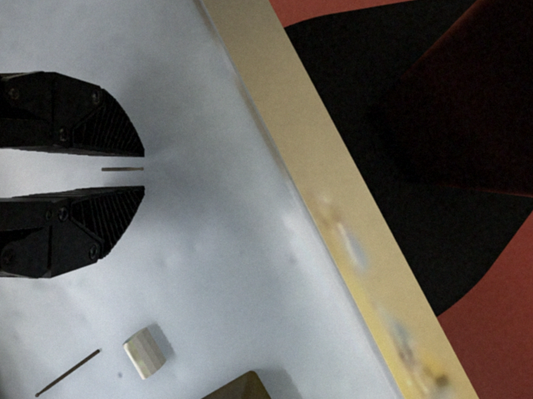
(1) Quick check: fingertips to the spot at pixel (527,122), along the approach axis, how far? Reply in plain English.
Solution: Measured along the approach axis, the fingertips are short of the spot at pixel (527,122) by 7.0 centimeters.
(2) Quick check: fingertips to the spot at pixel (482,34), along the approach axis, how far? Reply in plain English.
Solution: Measured along the approach axis, the fingertips are short of the spot at pixel (482,34) by 5.6 centimeters.
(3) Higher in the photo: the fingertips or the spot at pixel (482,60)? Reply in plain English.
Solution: The spot at pixel (482,60) is higher in the photo.
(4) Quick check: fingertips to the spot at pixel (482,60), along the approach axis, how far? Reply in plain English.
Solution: Measured along the approach axis, the fingertips are short of the spot at pixel (482,60) by 7.4 centimeters.
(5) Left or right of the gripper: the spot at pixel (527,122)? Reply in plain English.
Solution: The side of the gripper that the spot at pixel (527,122) is on is the right.
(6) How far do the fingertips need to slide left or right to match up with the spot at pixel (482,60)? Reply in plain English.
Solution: Measured left/right from the fingertips, the spot at pixel (482,60) sits 20.8 centimeters to the right.
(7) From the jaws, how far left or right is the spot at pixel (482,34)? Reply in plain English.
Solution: Measured left/right from the fingertips, the spot at pixel (482,34) sits 20.1 centimeters to the right.
